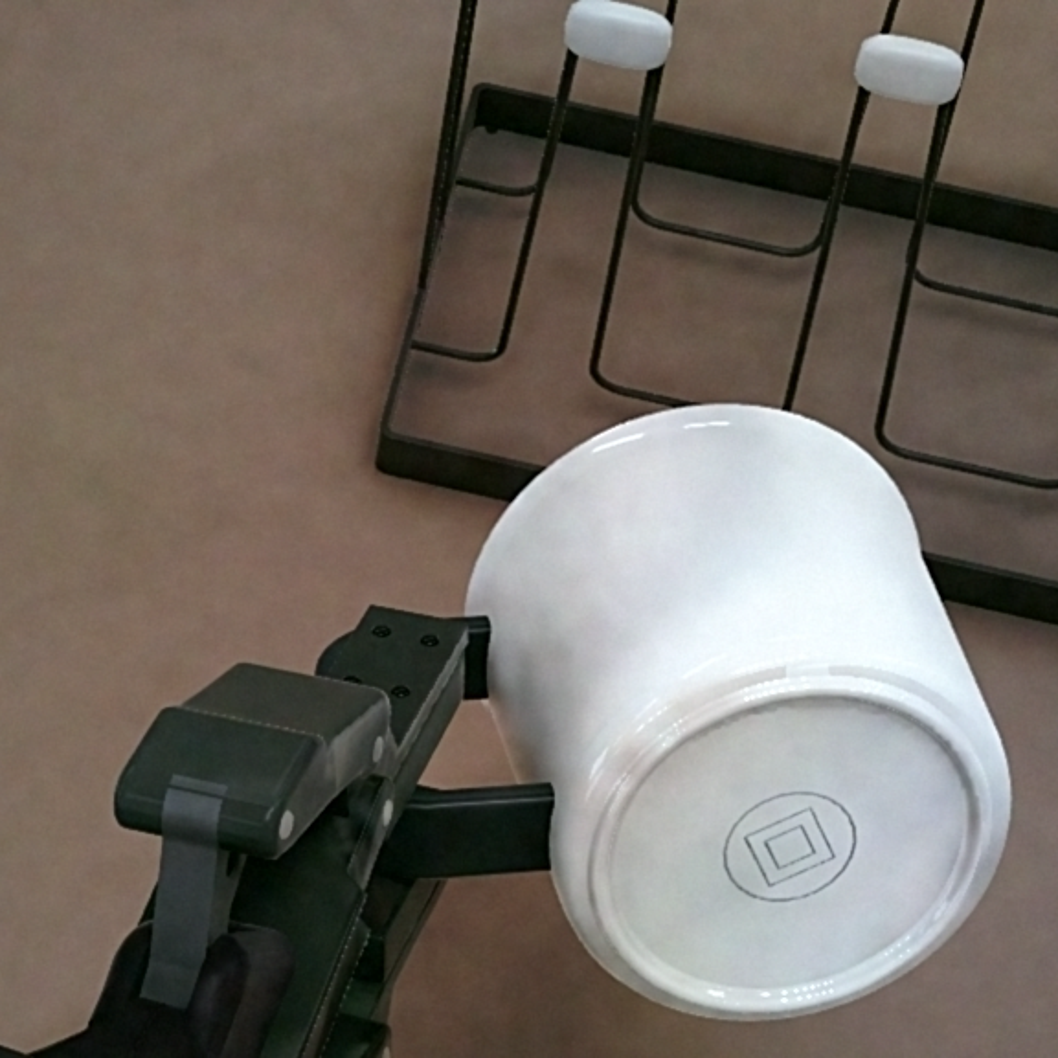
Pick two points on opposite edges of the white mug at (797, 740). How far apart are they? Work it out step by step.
Physical size ~ 11.6 cm
Endpoints: (468, 585), (1005, 839)
Apparent size = sqrt((1005 - 468)**2 + (839 - 585)**2) = 594 px
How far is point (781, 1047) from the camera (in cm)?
87.0
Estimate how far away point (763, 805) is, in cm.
66.4
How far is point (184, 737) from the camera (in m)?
0.582
